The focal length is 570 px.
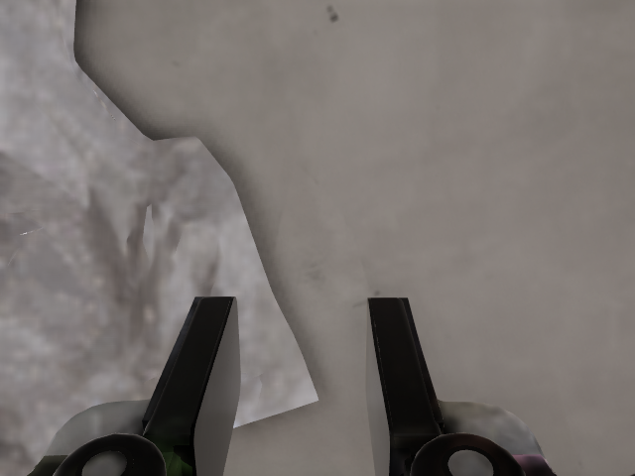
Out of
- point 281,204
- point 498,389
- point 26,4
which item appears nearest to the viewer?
point 26,4

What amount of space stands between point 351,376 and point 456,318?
0.112 ft

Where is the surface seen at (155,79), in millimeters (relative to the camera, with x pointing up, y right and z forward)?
(37, -38, 131)

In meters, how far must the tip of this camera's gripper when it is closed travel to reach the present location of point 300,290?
0.05

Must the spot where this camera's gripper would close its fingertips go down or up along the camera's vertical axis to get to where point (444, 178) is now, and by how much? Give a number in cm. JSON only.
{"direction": "up", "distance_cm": 3.4}

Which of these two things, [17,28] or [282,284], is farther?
[282,284]

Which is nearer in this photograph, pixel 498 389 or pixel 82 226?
pixel 82 226

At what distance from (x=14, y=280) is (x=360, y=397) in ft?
0.32

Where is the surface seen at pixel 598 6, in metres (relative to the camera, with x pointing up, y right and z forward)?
(0.052, 0.063, 0.127)

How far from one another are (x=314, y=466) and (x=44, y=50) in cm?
13.6

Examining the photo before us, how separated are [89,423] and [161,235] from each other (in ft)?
0.23

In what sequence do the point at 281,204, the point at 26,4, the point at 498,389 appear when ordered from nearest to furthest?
the point at 26,4, the point at 281,204, the point at 498,389

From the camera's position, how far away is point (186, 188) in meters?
0.14

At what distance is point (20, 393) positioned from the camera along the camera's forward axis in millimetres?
157

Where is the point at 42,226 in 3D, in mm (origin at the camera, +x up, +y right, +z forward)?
(3, -66, 135)

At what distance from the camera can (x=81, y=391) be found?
0.514 ft

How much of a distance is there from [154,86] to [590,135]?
0.10 meters

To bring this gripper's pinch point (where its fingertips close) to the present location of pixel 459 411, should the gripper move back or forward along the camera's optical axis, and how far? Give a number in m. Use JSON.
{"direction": "back", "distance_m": 0.031}

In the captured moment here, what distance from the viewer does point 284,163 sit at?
0.14 meters

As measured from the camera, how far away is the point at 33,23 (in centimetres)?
12.1

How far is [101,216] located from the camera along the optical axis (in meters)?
0.14

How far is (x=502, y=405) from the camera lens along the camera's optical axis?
168 millimetres

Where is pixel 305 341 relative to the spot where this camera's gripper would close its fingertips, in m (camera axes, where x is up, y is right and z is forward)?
(-0.009, 0.000, 0.052)

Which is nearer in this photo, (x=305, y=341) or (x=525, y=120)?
(x=525, y=120)

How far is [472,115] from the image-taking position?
136 mm

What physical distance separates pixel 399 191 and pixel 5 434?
13.1cm

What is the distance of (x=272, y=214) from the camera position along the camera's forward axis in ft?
0.47
